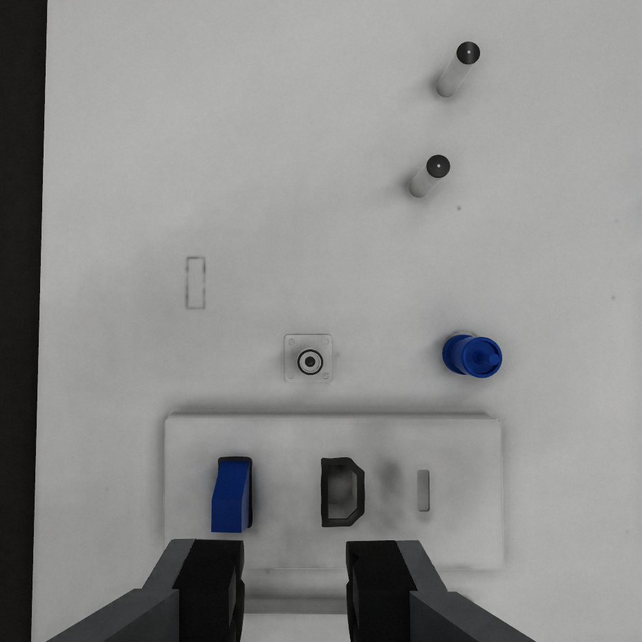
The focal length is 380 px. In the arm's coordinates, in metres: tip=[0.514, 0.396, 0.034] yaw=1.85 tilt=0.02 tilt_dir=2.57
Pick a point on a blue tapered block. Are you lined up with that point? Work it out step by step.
Blue tapered block: at (234, 506)
Where the gripper would land: (293, 477)
Offset right in the picture ~ -0.018 m
Offset up in the picture ~ -0.002 m
Picture right, in the arm's axes = (cos(yaw), sin(yaw)) = (cos(1.85), sin(1.85)) = (-0.276, 0.961)
Picture up, in the arm's axes = (-sin(yaw), cos(yaw)) = (-0.961, -0.276)
Move = offset right * picture right + offset up * picture up = -0.018 * (-0.276, 0.961) + (-0.002) * (-0.961, -0.276) = (0.007, -0.017) m
Target = tip + move = (0.514, 0.396) + (0.007, -0.017) = (0.521, 0.379) m
Length of the move = sqrt(0.007**2 + (-0.017)**2) = 0.018 m
Lined up (within 0.02 m)? 0.018 < 0.02, so yes
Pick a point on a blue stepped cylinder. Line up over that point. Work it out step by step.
Blue stepped cylinder: at (480, 358)
Where the gripper would land: (293, 477)
Offset right in the picture ~ 0.061 m
Offset up in the picture ~ 0.041 m
Picture right, in the arm's axes = (cos(yaw), sin(yaw)) = (cos(1.85), sin(1.85)) = (-0.276, 0.961)
Picture up, in the arm's axes = (-sin(yaw), cos(yaw)) = (-0.961, -0.276)
Move = offset right * picture right + offset up * picture up = 0.061 * (-0.276, 0.961) + 0.041 * (-0.961, -0.276) = (-0.056, 0.047) m
Target = tip + move = (0.514, 0.396) + (-0.056, 0.047) = (0.458, 0.443) m
Length of the move = sqrt((-0.056)**2 + 0.047**2) = 0.073 m
Lined up before moving (within 0.02 m)? 0.073 >= 0.02, so no
